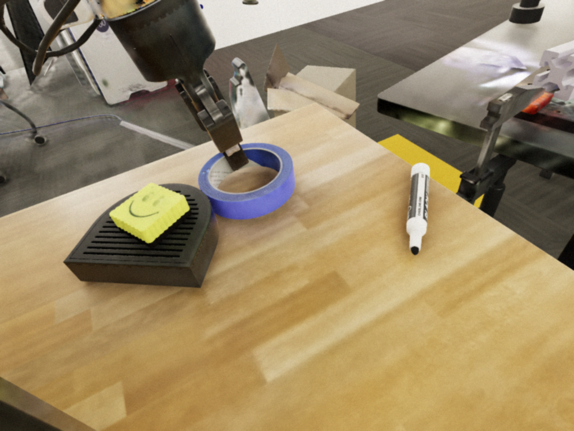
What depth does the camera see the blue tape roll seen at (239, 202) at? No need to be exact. It's roughly 33 cm from the lens.
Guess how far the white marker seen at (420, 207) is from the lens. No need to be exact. About 30 cm from the camera.
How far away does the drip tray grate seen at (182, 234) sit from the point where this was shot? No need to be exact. The drip tray grate seen at (182, 234) sits about 30 cm away.
